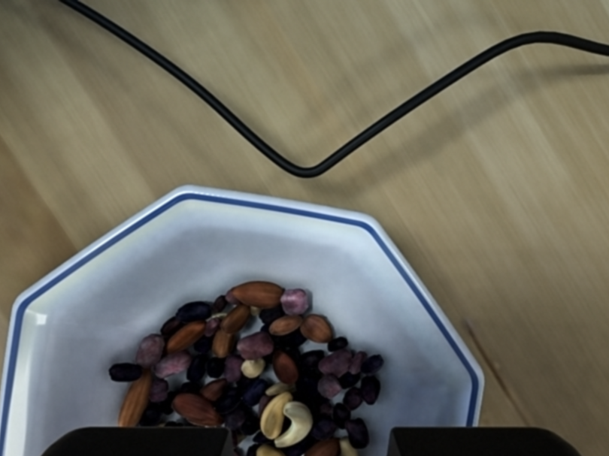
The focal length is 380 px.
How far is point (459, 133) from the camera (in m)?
0.18
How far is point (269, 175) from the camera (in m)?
0.18
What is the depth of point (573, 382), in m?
0.19
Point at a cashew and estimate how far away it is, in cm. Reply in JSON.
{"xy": [274, 414], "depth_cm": 15.9}
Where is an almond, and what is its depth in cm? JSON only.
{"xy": [283, 372], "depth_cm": 16.7}
